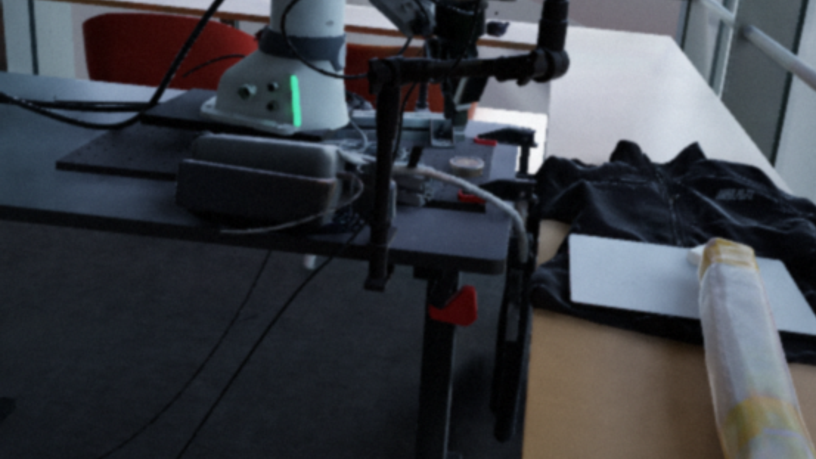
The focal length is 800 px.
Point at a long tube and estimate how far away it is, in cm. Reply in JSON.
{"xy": [757, 444], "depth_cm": 65.9}
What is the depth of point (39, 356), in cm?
203.0
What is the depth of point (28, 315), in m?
2.206
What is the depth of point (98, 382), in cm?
194.7
